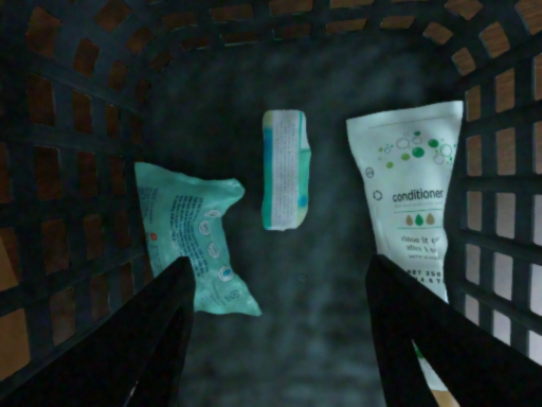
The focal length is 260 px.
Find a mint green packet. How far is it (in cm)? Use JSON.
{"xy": [181, 208], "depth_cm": 16.4}
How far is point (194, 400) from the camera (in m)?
0.236
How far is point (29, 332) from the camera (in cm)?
11.8
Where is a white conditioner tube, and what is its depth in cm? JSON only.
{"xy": [412, 204], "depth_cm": 17.0}
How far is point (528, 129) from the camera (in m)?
0.135
